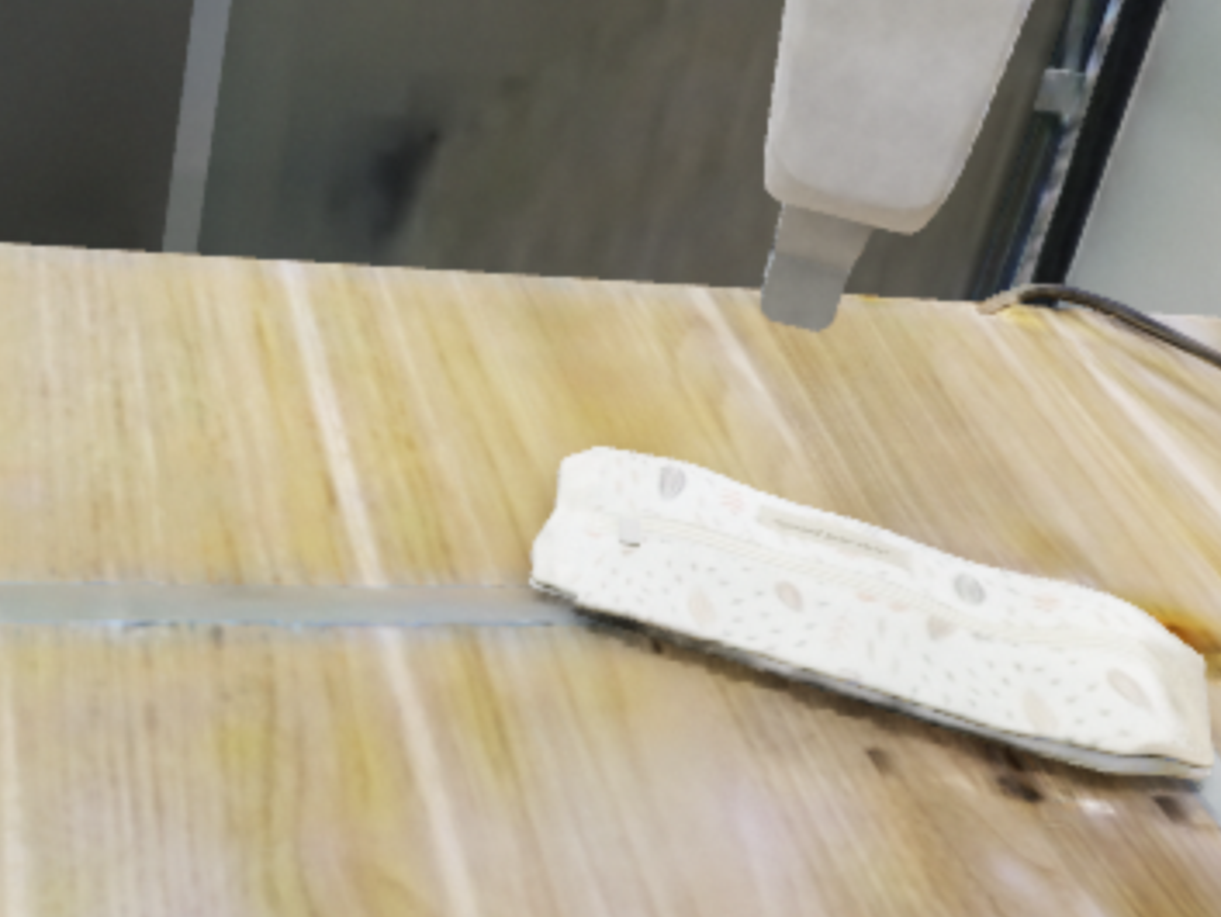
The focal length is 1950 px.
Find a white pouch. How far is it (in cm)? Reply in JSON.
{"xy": [925, 652], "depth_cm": 59.9}
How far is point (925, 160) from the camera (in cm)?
38.8
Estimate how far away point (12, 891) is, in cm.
46.0
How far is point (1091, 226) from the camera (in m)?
2.352
